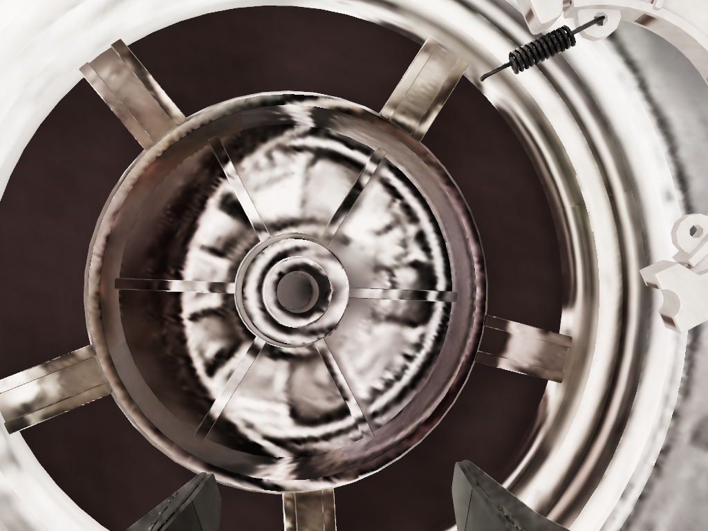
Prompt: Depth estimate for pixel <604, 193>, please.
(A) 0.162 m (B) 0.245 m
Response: (B) 0.245 m

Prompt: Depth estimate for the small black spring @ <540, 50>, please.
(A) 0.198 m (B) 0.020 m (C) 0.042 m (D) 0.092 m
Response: (A) 0.198 m

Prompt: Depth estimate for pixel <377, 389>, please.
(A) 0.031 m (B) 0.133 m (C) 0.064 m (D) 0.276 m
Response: (D) 0.276 m

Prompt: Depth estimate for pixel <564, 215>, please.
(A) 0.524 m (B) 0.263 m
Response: (B) 0.263 m

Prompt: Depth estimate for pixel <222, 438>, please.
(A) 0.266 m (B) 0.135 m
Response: (A) 0.266 m

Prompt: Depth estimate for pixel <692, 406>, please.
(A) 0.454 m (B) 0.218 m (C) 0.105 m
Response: (B) 0.218 m

